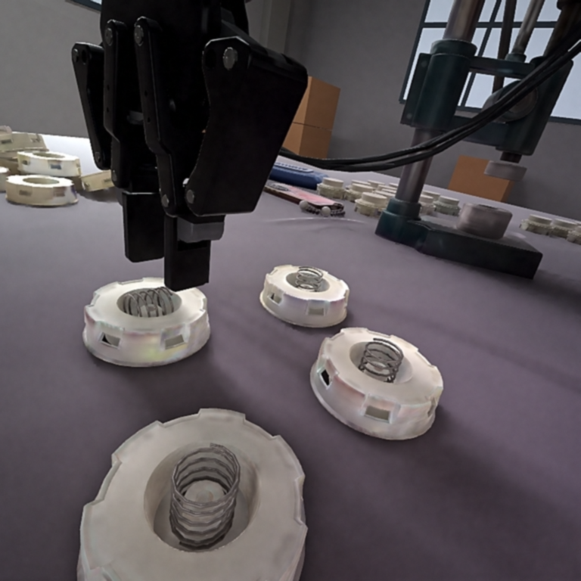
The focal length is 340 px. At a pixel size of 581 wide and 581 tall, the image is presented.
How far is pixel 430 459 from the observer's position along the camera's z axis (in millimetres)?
143

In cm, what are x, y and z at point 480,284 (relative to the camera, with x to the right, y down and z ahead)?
(20.6, -0.6, 36.5)

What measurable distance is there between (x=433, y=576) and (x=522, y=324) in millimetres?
247

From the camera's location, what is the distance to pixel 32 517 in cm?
9.9

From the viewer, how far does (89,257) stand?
0.26 metres

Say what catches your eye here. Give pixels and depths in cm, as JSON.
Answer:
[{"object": "grey spring", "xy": [163, 303], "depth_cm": 18.0}]

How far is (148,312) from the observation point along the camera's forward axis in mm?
174

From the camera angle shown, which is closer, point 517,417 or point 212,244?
point 517,417

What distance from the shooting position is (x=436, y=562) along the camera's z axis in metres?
0.11

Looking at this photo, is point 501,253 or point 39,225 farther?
point 501,253

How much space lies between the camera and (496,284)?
1.237ft

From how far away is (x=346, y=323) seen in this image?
23.7cm

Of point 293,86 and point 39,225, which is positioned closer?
point 293,86

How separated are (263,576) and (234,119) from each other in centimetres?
12.5

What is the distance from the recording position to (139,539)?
0.08 m

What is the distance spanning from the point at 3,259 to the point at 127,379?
160 millimetres

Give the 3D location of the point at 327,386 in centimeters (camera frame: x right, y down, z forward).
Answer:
(1.8, 4.6, 15.9)

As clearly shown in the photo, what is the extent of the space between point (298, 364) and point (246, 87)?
0.440 ft
